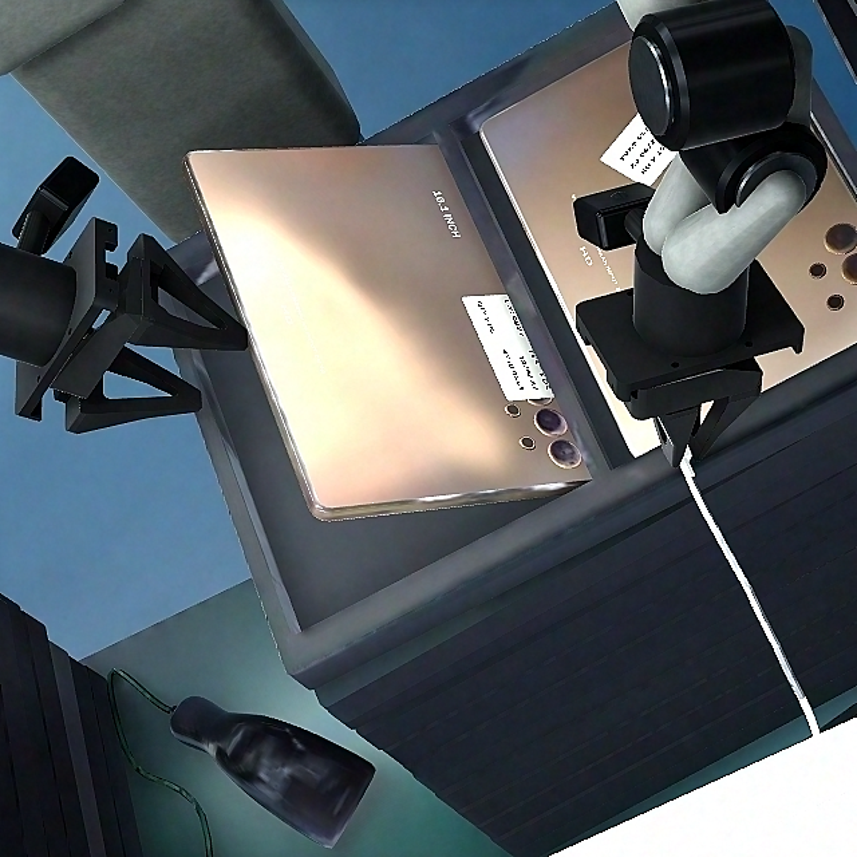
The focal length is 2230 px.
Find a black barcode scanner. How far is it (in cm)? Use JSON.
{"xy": [292, 767], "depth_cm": 155.3}
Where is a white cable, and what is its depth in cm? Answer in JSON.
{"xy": [694, 489], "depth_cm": 119.6}
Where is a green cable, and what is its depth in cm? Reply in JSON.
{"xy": [209, 853], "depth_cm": 161.3}
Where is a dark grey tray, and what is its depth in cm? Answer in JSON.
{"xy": [379, 688], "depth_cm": 126.6}
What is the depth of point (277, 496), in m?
1.318
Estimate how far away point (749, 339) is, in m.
1.120
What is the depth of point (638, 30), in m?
1.022
